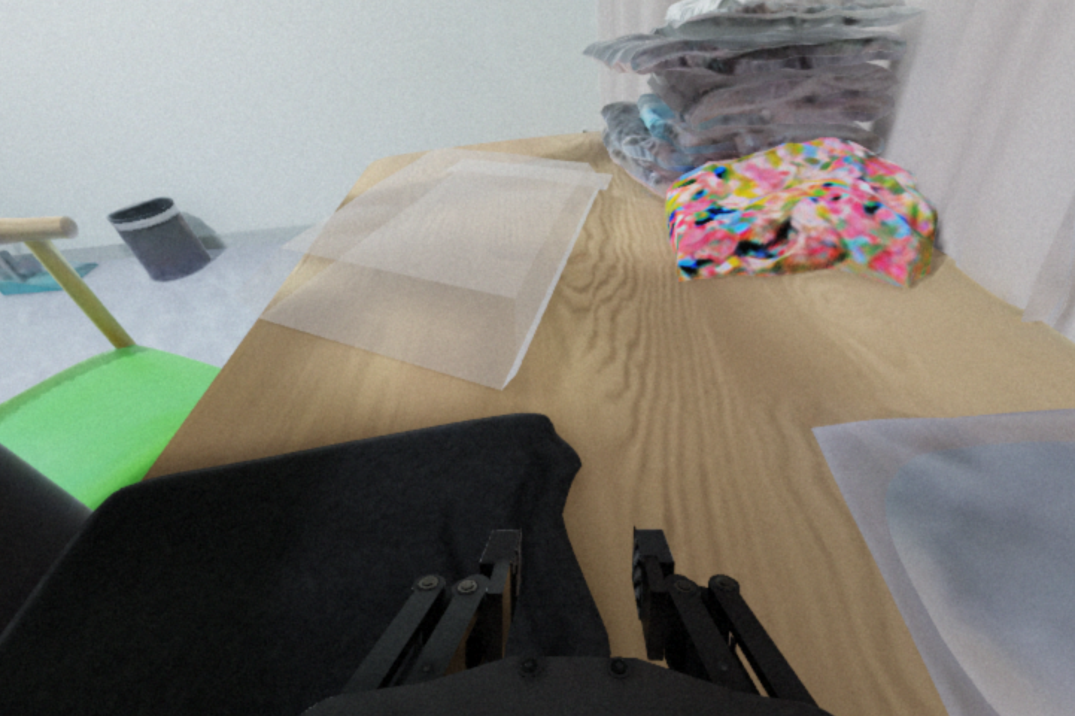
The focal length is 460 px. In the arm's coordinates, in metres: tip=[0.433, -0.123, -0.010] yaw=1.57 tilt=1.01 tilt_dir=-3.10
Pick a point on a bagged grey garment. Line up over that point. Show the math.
Bagged grey garment: at (761, 58)
Where the gripper would land: (589, 636)
Gap right in the image ≈ 0.165 m
Gap up in the image ≈ 0.411 m
Image right, in the arm's axes = (cos(yaw), sin(yaw)) = (cos(1.57), sin(1.57)) = (0.001, 1.000)
Image up, in the arm's axes = (-sin(yaw), cos(yaw)) = (-1.000, 0.001)
Move = gap right · image right + gap up · image up = 0.165 · (0.001, 1.000) + 0.411 · (-1.000, 0.001) = (-0.411, 0.165) m
Target = tip + move = (0.433, -0.123) + (-0.411, 0.165) = (0.022, 0.042) m
Length of the move = √((-0.411)² + 0.165²) = 0.443 m
Lined up before the move (within 0.02 m)? 0.443 ≥ 0.02, so no
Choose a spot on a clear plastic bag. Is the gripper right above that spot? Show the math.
Clear plastic bag: at (443, 267)
Where the gripper would land: (589, 636)
Gap right in the image ≈ -0.108 m
Gap up in the image ≈ 0.236 m
Image right, in the arm's axes = (cos(yaw), sin(yaw)) = (cos(1.57), sin(1.57)) = (0.001, 1.000)
Image up, in the arm's axes = (-sin(yaw), cos(yaw)) = (-1.000, 0.001)
Move = gap right · image right + gap up · image up = -0.108 · (0.001, 1.000) + 0.236 · (-1.000, 0.001) = (-0.236, -0.108) m
Target = tip + move = (0.433, -0.123) + (-0.236, -0.108) = (0.197, -0.231) m
Length of the move = √((-0.236)² + (-0.108)²) = 0.260 m
Lined up (within 0.02 m)? 0.260 ≥ 0.02, so no
